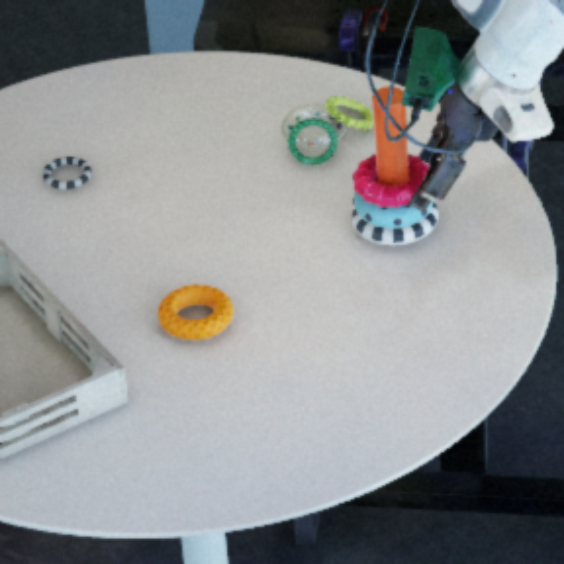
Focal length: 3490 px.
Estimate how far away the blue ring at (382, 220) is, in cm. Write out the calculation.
Real size: about 8.2 cm
Edge pixels: (356, 208), (424, 217)
Size in pixels = sqrt((424 - 356)^2 + (217 - 208)^2) = 69 px
Distance from the camera = focal length * real size / size in pixels = 3490 * 8.2 / 69 = 414.8 cm
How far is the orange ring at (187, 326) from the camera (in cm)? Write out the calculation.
Real size: about 8.7 cm
Edge pixels: (159, 312), (233, 312)
Size in pixels = 233 - 159 = 74 px
Distance from the camera = focal length * real size / size in pixels = 3490 * 8.7 / 74 = 410.3 cm
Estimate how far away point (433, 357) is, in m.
4.07
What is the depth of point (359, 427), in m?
3.98
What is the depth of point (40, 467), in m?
3.94
